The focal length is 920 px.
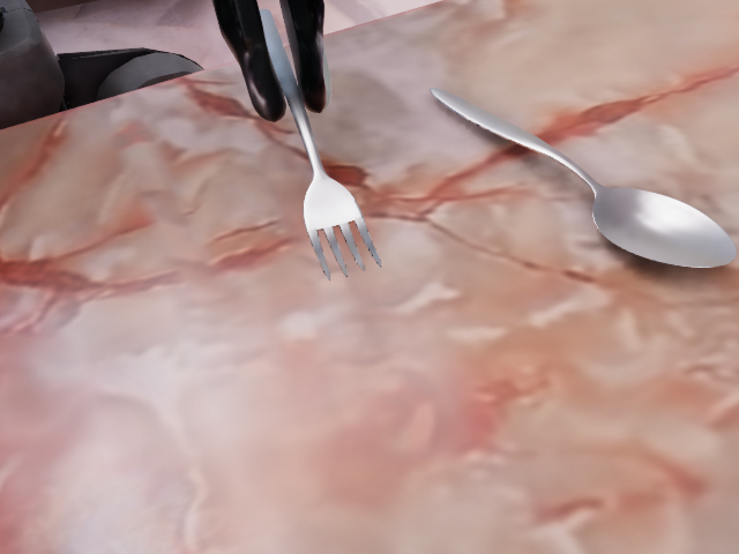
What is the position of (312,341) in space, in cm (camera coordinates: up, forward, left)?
(-2.7, 38.6, 2.4)

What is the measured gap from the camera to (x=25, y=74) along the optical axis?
538 millimetres

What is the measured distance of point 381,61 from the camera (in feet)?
1.715

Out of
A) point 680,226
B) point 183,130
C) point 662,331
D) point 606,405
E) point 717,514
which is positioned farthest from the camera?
point 183,130

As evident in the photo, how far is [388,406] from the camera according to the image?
1.187ft

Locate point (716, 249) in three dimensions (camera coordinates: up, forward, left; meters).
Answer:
(0.012, 0.391, -0.148)

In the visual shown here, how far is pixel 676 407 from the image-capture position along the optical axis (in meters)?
0.354

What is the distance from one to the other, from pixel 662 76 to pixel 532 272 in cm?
16.8

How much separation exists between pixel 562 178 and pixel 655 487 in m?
0.170

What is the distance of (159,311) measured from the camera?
40.2 centimetres

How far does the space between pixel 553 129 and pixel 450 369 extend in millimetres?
164

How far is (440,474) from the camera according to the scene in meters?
0.340

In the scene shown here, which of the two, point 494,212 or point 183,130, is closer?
point 494,212

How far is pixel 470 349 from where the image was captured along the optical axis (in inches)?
14.92

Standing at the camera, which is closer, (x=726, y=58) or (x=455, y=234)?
(x=455, y=234)

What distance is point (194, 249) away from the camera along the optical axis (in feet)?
1.401

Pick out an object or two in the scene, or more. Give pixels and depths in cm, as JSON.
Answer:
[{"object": "silver spoon", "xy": [664, 240], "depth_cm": 40.9}, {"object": "silver fork", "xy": [318, 204], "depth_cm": 37.3}]

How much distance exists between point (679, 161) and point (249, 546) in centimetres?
27.8
